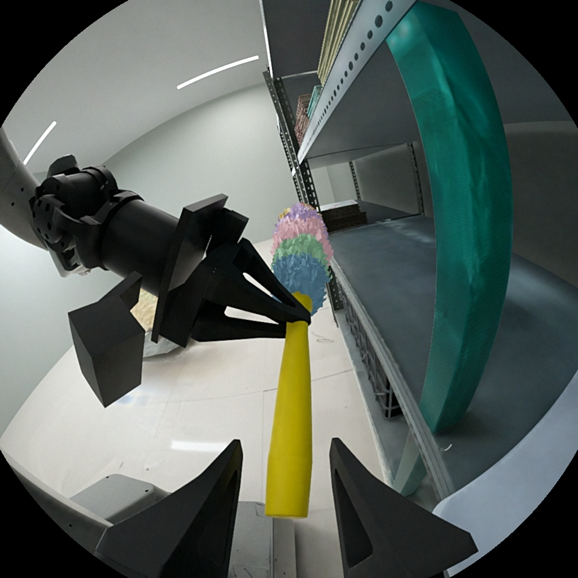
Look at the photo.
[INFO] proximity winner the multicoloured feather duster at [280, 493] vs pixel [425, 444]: The multicoloured feather duster at [280, 493].
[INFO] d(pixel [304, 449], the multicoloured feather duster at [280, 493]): 2 cm.
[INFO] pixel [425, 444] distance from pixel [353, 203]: 113 cm.
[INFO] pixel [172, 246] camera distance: 11 cm.
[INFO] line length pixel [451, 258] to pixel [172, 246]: 18 cm.
